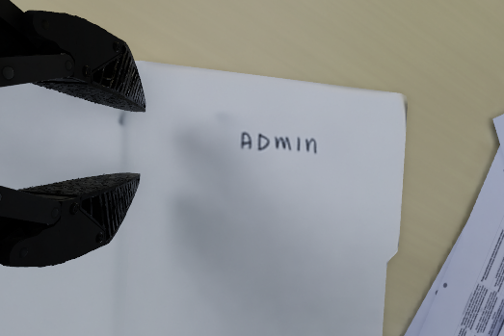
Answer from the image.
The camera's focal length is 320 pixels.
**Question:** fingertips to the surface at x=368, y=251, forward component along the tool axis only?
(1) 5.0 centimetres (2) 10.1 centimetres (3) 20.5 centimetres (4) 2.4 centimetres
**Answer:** 2

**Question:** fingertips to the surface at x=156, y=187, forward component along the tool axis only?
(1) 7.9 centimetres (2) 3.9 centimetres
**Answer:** 2

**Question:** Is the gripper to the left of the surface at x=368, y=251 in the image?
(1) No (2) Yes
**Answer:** 2

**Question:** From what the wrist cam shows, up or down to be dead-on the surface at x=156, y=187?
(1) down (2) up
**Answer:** 1

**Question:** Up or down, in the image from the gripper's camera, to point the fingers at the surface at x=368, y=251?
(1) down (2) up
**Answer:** 1

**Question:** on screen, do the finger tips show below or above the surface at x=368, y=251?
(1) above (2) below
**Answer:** 1

